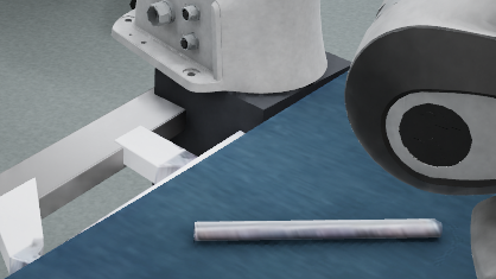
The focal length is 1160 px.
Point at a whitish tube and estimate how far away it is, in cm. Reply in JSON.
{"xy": [320, 230], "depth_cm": 86.9}
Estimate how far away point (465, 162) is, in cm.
50.3
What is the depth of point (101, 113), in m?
2.549
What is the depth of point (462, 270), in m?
0.850
